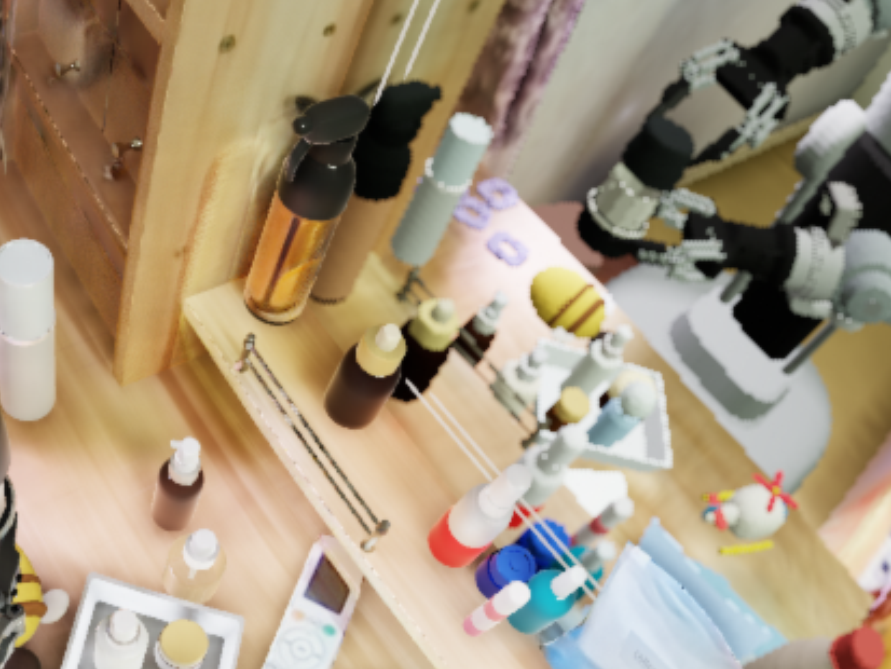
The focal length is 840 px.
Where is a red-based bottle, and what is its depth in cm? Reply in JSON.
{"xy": [469, 525], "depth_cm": 51.4}
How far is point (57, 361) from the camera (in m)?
0.674
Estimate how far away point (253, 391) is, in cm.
60.4
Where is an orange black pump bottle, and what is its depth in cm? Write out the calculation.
Position in the image: (290, 223)
Edges: (273, 198), (340, 218)
Span in pixels = sqrt((340 - 273)**2 + (218 - 198)**2) = 70 px
Real span ~ 4.8 cm
Depth = focal length * real span / span in pixels = 840 * 4.8 / 70 = 57.6 cm
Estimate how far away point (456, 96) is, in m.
0.487
